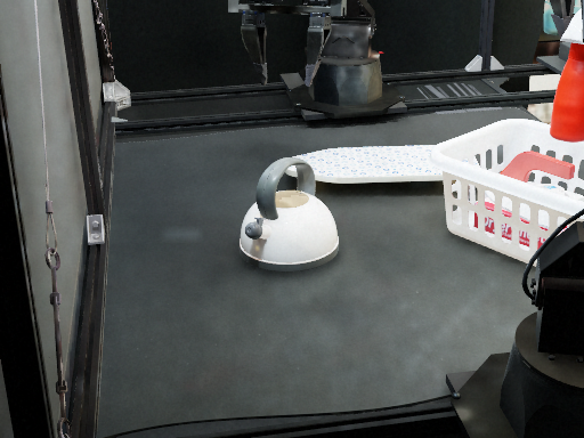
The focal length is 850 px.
1. What's the camera's distance to the white dome-shaped container at 292,240?
101.0 cm.
2. Does the white basket at 488,137 appear closer to the camera than the spot at pixel 378,345 in this picture?
No.
3. Determine the distance from the white dome-shaped container at 292,240 to the spot at pixel 91,243.
25.4 cm.
4. Which one is farther, camera-wise: the spot at pixel 90,165 or the spot at pixel 126,75?
The spot at pixel 126,75.
5. which is nearer, the spot at pixel 461,243 or the spot at pixel 408,100
The spot at pixel 461,243.
6. How far away does the spot at pixel 91,243 sit from the point where this was shot?
106.0 cm.
7. Can you tell if the spot at pixel 288,165 is more than 220 cm away from the camera?
No.
